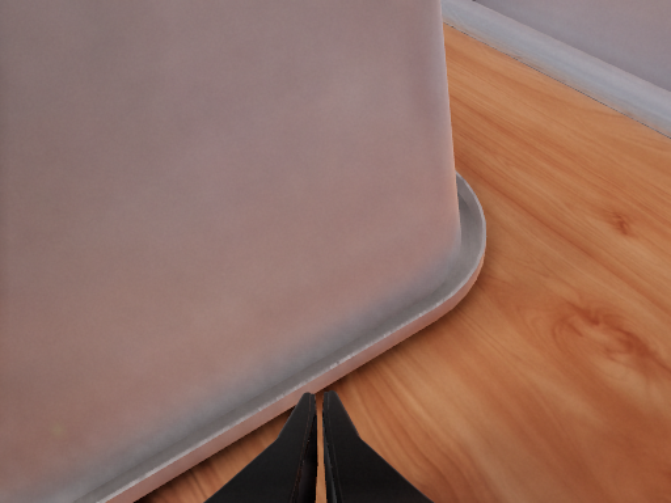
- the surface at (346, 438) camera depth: 105 mm
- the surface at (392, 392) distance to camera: 205 mm
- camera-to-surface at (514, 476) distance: 183 mm
